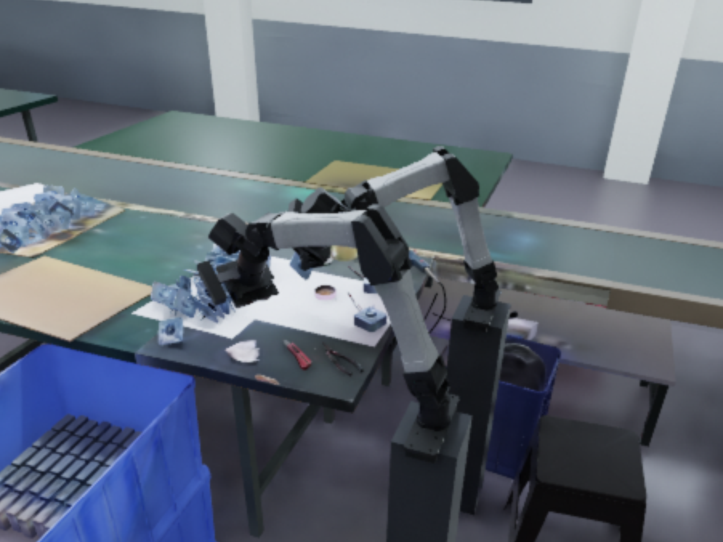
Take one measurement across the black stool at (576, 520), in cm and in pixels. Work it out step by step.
Real size ≈ 36.9 cm
Edge pixels: (511, 512), (642, 529)
Size in pixels = √((642 − 511)² + (529 − 512)²) = 132 px
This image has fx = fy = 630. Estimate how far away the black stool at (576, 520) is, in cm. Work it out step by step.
Distance from the camera = focal length × real size ÷ size in pixels = 630 × 36.9 ÷ 132 = 176.1 cm
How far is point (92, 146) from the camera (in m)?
2.84
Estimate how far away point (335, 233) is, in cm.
115.9
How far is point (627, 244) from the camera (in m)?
2.19
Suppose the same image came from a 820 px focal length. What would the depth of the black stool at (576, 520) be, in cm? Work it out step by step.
Distance from the camera = focal length × real size ÷ size in pixels = 820 × 36.9 ÷ 132 = 229.2 cm
